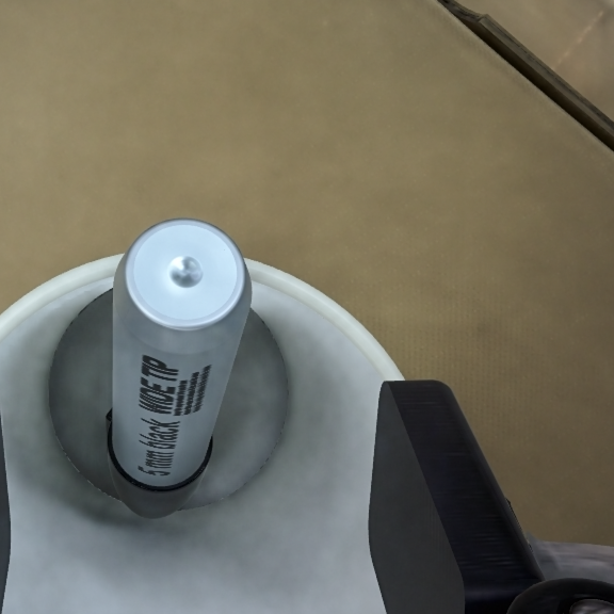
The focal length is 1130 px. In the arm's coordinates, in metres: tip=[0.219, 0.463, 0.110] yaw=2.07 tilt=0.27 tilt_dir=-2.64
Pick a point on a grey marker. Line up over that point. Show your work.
Grey marker: pixel (159, 275)
Spot straight below the gripper: (179, 372)
Gap right in the picture ≈ -0.003 m
Gap up in the picture ≈ 0.015 m
Picture right, in the arm's axes = (cos(yaw), sin(yaw)) = (cos(2.07), sin(2.07)) = (-0.479, 0.878)
Picture up, in the arm's axes = (-sin(yaw), cos(yaw)) = (-0.878, -0.479)
Move = gap right · picture right + gap up · picture up = -0.003 · (-0.479, 0.878) + 0.015 · (-0.878, -0.479) = (-0.012, -0.010) m
New position = tip + move = (0.219, 0.463) + (-0.012, -0.010) = (0.207, 0.453) m
Length of the move = √((-0.012)² + (-0.010)²) = 0.016 m
Already lined up (within 0.02 m)? 0.016 < 0.02, so yes
